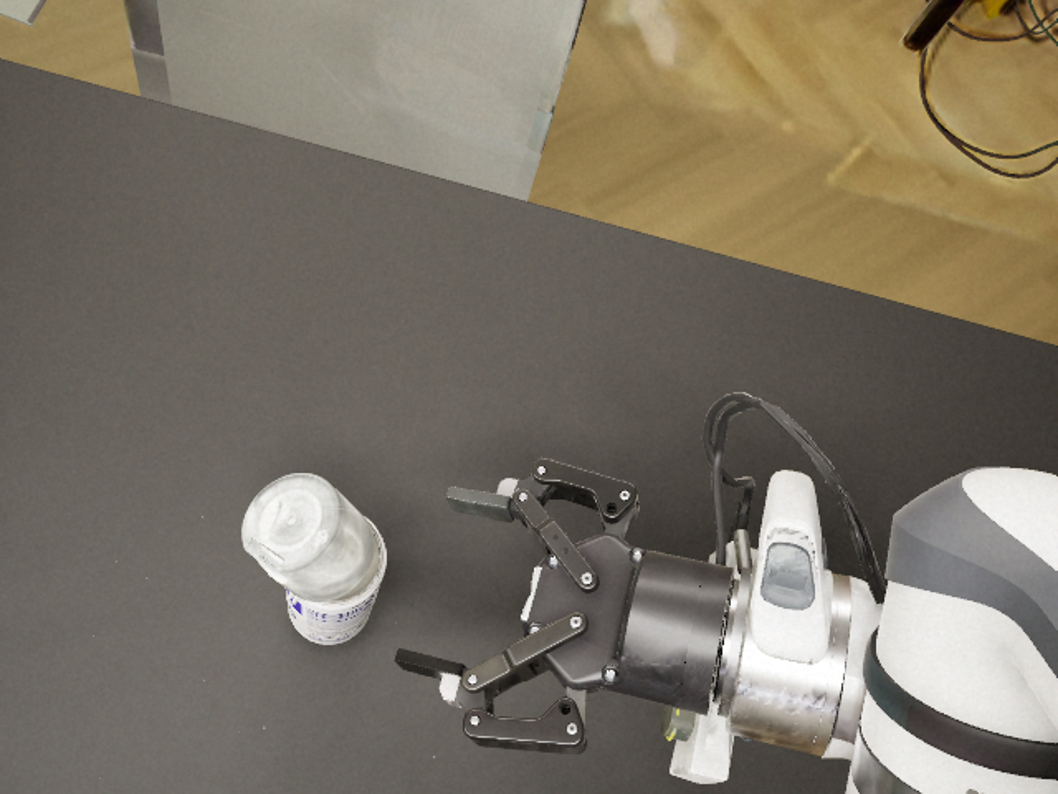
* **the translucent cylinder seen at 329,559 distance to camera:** 0.532 meters
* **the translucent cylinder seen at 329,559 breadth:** 0.075 meters
